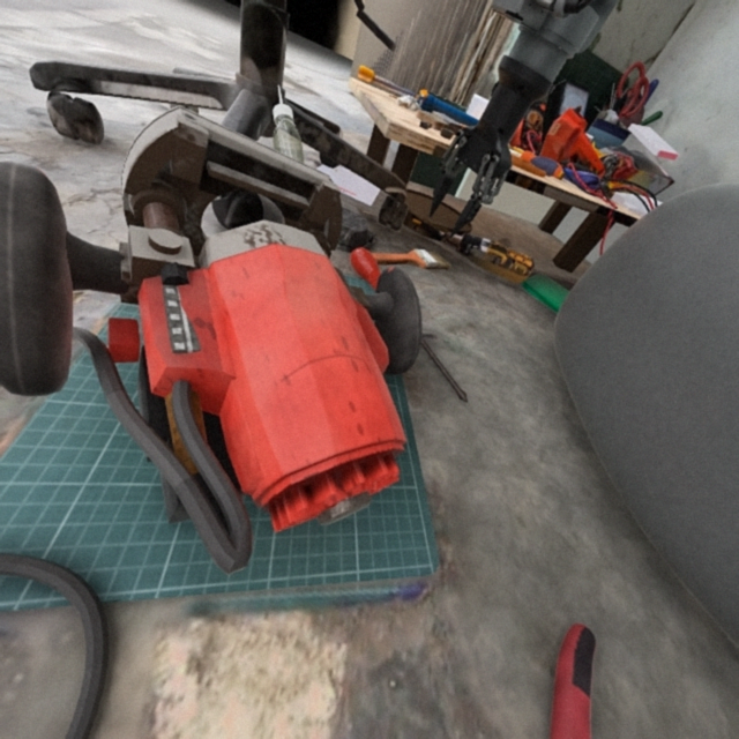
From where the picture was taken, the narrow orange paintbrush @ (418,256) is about 55.9 centimetres away.
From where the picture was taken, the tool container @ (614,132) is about 86.7 centimetres away.
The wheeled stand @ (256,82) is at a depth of 49.0 centimetres.
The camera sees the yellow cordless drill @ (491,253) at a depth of 62.0 centimetres.
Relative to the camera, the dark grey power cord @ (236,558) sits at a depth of 11.3 centimetres.
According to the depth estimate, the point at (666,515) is 21.9 centimetres from the camera.
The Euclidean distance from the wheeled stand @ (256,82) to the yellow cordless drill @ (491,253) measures 50.2 centimetres.
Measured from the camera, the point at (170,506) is 16.8 centimetres away.
